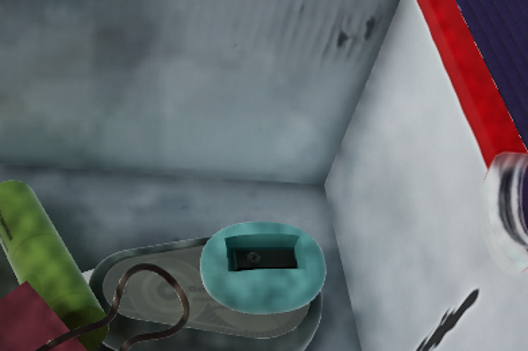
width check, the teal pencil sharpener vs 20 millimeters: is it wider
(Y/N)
Y

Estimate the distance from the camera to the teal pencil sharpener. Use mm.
246

